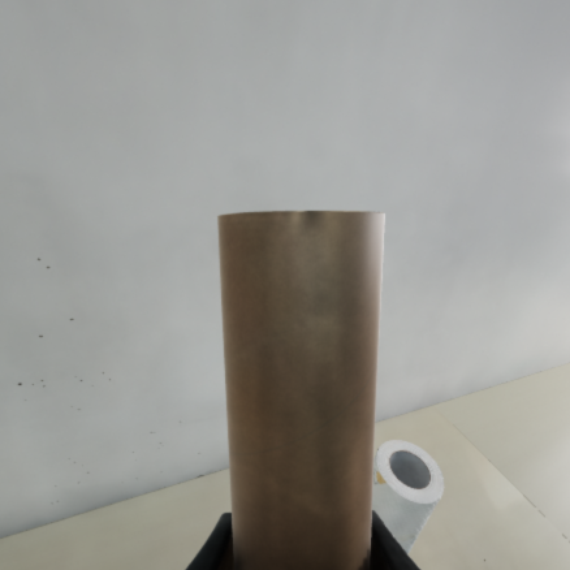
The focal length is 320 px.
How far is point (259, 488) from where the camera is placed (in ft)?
0.30

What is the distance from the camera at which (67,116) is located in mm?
284

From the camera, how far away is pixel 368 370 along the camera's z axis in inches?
3.54

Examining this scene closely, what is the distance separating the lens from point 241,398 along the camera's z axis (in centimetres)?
9.0

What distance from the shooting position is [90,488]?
0.50 meters

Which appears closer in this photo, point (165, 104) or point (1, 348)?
point (165, 104)

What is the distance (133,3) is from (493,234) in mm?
637

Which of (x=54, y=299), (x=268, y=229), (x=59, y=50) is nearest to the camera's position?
(x=268, y=229)

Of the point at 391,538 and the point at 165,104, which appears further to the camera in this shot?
the point at 165,104

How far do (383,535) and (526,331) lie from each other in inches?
37.75

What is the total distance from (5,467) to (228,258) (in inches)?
21.39

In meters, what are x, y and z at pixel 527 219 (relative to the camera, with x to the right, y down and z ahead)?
(0.481, -0.130, 0.616)

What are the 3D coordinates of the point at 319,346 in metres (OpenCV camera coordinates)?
(0.009, 0.015, 0.080)

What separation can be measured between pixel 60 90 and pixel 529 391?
4.006 ft

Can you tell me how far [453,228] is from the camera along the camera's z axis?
0.55 meters

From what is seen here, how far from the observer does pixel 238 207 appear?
38.2 centimetres

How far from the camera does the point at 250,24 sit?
302 mm

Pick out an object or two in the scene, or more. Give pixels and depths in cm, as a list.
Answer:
- empty brown cardboard tube [328, 375]: 8.2 cm
